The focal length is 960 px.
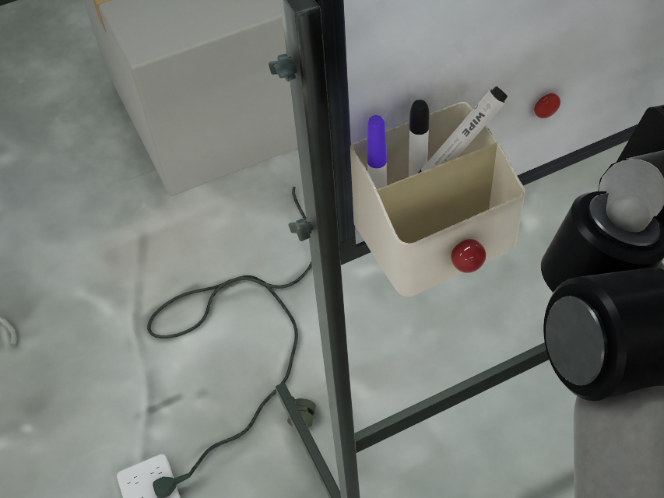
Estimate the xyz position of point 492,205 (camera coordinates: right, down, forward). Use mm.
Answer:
(149, -41, 889)

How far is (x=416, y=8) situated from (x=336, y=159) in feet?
0.51

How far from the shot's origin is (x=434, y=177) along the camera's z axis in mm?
823

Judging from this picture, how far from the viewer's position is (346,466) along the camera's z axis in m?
1.31

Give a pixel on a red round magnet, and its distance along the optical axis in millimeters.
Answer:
(476,256), 812 millimeters

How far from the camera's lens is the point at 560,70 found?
0.89 m

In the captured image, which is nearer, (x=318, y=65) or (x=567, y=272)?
(x=567, y=272)

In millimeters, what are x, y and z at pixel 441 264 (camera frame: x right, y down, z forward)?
(96, 14, 839)

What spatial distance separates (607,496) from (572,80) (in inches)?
20.39

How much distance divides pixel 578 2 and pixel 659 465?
1.561 feet

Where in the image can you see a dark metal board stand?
[298, 29]

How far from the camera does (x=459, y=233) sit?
814 mm

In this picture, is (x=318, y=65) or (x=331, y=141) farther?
(x=331, y=141)

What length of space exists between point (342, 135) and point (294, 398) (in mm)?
971

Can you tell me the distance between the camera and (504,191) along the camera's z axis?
0.85 m

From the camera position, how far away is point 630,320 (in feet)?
1.53

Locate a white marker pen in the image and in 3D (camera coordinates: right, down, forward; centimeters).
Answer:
(469,128), at (11.8, -10.3, 82.2)

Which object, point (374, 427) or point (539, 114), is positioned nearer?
point (539, 114)

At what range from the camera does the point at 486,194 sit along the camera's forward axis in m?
0.88

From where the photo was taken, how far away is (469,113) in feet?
2.71
